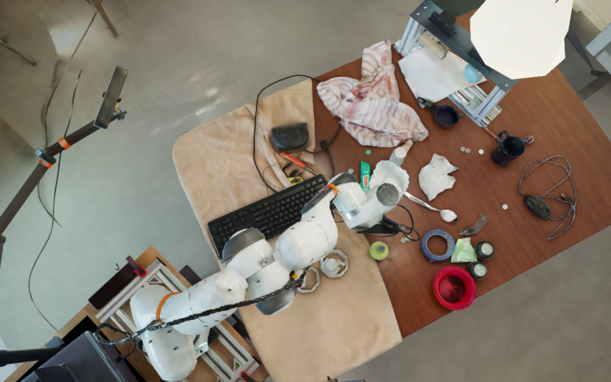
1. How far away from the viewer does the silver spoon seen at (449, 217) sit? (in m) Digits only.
1.70
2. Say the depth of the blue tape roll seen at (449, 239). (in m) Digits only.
1.65
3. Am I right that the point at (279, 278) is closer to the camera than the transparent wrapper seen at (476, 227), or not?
Yes.
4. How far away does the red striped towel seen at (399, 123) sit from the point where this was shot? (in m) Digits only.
1.79
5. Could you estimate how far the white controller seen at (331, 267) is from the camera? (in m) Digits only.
1.52
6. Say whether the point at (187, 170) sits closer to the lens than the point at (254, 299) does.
No.
